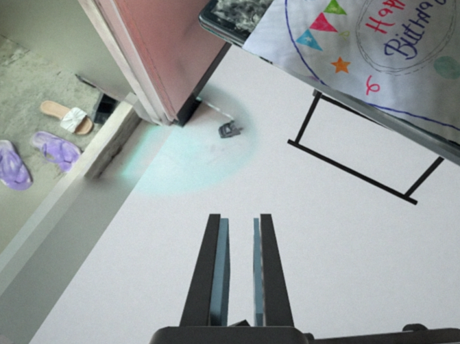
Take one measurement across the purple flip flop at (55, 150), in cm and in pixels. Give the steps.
Physical size ≈ 10.4 cm
Opposite edges: (49, 162), (62, 138)
Size in pixels = √((62 − 49)² + (162 − 138)²) = 27 px
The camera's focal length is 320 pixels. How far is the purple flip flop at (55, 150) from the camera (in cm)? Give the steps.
Distance = focal length × physical size ÷ size in pixels = 320 × 10.4 ÷ 27 = 123.3 cm
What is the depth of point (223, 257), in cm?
10.2
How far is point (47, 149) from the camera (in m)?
1.223
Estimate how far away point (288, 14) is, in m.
0.750
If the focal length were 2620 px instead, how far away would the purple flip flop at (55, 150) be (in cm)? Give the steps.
Distance = focal length × physical size ÷ size in pixels = 2620 × 10.4 ÷ 27 = 1009.2 cm
